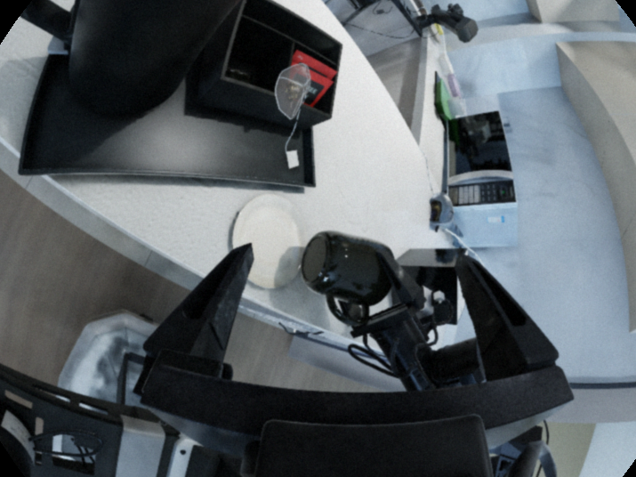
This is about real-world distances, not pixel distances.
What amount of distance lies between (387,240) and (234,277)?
1.602 feet

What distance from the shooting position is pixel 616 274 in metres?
0.53

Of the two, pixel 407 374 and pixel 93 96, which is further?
pixel 407 374

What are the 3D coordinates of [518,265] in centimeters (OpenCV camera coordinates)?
(84.2, 11.1, 87.2)

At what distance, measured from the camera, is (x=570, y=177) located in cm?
82.6

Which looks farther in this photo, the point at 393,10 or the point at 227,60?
the point at 393,10

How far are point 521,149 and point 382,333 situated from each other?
4.715 feet

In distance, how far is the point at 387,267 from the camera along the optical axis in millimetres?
294

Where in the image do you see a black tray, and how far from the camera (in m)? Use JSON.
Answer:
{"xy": [211, 134], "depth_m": 0.258}

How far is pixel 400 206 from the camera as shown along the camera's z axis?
61.0 centimetres

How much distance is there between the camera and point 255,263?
299 mm

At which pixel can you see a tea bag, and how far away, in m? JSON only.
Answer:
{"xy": [296, 84], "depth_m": 0.247}

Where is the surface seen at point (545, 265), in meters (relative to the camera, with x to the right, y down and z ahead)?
(0.937, 0.107, 0.785)

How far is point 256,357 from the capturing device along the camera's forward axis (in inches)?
49.42

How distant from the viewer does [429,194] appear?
2.568 ft

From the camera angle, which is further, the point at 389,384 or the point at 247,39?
the point at 389,384

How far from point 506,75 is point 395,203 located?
161.2 cm

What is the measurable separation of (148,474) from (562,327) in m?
1.23

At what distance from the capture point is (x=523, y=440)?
188mm

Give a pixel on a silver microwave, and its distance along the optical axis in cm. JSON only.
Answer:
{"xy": [474, 158], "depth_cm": 84.6}
